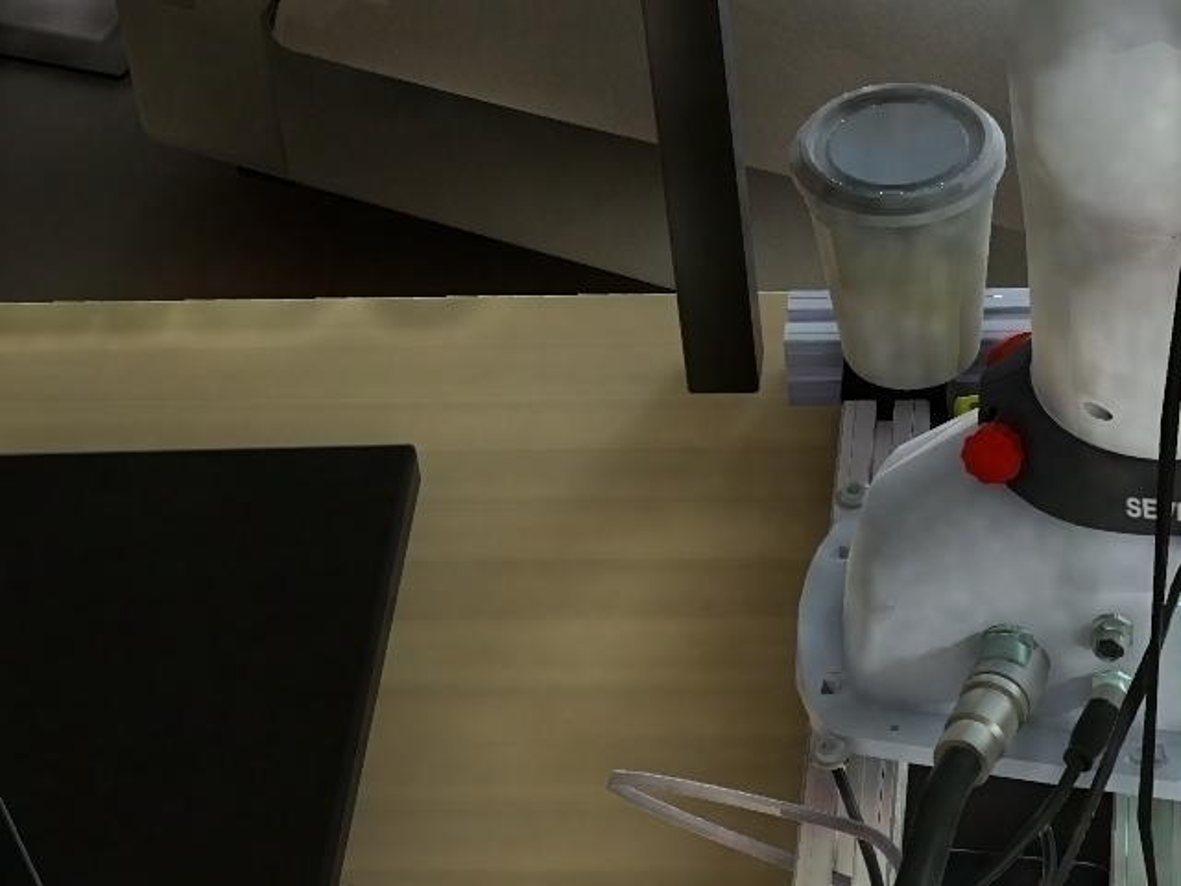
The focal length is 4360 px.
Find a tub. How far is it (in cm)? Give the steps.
Pixel: (894, 275)
Edge pixels: (897, 83), (897, 389)
Size in pixels = 389 − 83 = 306 px
Real size ≈ 13.4 cm
Distance = focal length × real size ÷ size in pixels = 4360 × 13.4 ÷ 306 = 190.9 cm
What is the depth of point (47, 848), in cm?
177.1
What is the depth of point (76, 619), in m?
1.876
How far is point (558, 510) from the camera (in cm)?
193.2
